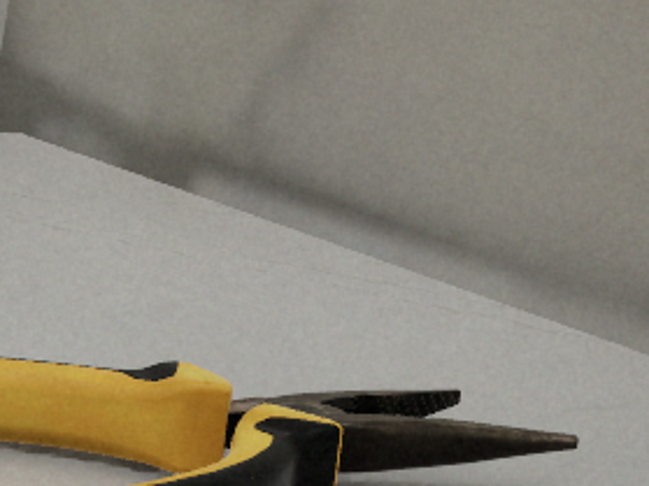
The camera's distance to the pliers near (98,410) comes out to 88.9 cm.
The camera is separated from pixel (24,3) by 127.5 cm.
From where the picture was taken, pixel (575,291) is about 110.9 cm away.
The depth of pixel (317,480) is 86.8 cm.
